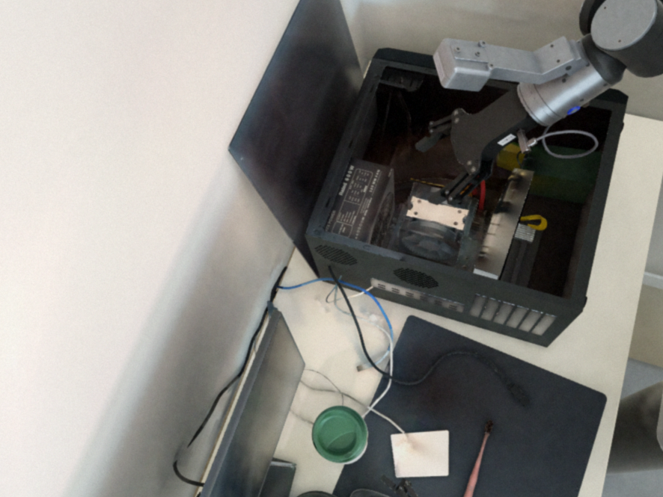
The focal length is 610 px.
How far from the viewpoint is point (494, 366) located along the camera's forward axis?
1.018 metres

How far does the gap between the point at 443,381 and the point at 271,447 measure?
306 mm

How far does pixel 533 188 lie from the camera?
3.472 feet

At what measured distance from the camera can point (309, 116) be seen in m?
0.947

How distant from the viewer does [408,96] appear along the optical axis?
42.49 inches

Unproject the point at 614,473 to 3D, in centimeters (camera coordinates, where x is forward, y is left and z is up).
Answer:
(124.5, -56.7, -45.1)

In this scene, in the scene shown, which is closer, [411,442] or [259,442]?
[259,442]

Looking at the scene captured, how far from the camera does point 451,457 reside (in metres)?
0.980

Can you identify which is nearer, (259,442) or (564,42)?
(564,42)

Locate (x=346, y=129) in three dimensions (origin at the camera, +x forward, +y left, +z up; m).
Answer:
(0.971, -0.023, 0.190)

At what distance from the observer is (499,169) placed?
1.103m

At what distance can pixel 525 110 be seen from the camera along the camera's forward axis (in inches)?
25.22

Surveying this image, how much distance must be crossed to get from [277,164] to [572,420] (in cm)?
61.4

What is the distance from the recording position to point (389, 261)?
899mm

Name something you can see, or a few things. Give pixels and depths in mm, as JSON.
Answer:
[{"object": "computer component", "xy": [508, 225], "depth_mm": 936}, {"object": "black monitor", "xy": [271, 394], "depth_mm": 806}, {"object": "white rectangular slab", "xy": [434, 459], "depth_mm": 975}]

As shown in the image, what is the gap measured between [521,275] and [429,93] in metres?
0.347

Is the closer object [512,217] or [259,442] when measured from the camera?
[259,442]

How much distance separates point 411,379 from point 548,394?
0.719 ft
